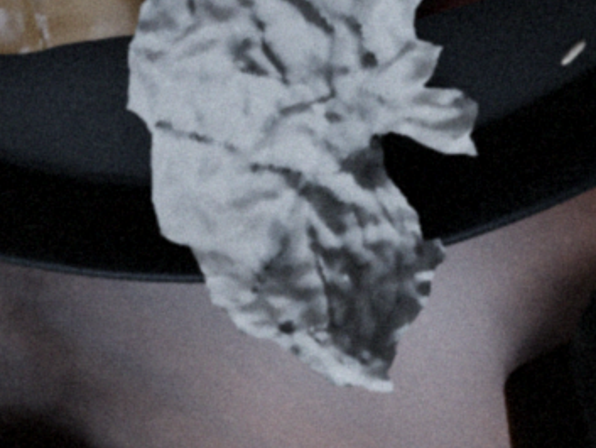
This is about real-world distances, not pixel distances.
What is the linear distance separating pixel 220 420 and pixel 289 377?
36mm

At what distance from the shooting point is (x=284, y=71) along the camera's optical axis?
126 millimetres

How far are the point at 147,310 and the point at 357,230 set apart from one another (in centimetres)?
9.6

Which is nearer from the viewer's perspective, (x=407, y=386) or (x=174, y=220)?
(x=174, y=220)

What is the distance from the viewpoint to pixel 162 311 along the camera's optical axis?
222 mm

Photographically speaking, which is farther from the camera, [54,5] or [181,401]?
[181,401]

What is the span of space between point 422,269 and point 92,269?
8.8cm

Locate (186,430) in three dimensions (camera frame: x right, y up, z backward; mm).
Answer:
(-43, -79, -261)

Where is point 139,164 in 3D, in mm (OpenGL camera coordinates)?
(-45, 17, -181)

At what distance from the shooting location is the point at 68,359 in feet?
0.775

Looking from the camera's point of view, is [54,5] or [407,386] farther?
[407,386]

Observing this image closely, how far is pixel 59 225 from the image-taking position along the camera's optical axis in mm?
179

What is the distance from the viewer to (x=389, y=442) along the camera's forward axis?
265mm

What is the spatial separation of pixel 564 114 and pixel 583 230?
0.049 metres

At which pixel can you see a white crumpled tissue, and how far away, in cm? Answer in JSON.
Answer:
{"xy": [223, 83], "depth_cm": 12.8}

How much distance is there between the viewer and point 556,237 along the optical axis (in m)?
0.203

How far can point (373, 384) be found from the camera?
153mm

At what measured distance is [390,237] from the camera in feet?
0.521
